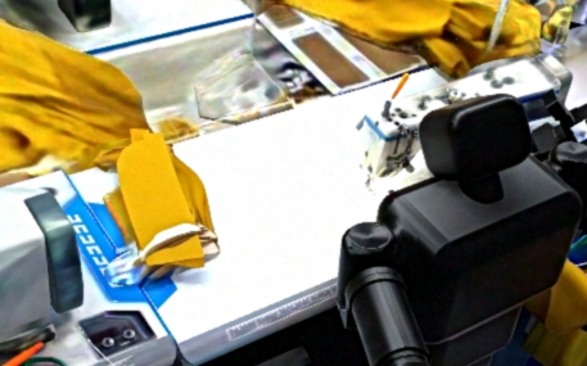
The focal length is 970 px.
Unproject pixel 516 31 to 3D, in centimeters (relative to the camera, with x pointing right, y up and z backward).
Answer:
(59.3, 40.3, -255.5)

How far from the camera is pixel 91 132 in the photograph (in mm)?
2208

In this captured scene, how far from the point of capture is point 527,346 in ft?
8.336

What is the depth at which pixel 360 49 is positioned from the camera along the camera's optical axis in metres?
2.591

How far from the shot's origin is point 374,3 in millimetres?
2694

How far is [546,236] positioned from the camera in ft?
5.124

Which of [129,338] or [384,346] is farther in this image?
[129,338]

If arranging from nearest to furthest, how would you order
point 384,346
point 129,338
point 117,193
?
point 384,346, point 129,338, point 117,193

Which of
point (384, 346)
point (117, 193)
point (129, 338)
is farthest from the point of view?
point (117, 193)

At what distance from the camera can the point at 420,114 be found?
205.9 centimetres

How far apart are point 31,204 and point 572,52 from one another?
1639mm

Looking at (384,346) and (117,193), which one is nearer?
(384,346)

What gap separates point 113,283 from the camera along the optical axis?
1910 mm

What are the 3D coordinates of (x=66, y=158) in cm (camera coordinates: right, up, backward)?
(-48.6, 5.1, -214.8)

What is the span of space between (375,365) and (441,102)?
0.897 meters

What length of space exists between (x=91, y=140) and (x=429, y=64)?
91.4 cm

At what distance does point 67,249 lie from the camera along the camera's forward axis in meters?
1.720

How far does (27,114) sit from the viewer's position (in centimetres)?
213.7

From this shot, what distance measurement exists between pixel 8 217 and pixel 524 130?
0.880 meters

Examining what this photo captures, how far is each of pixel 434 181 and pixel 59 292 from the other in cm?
69.7

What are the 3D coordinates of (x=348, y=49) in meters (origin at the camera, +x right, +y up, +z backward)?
(0.148, 0.352, -2.584)

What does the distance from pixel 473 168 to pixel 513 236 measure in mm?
133
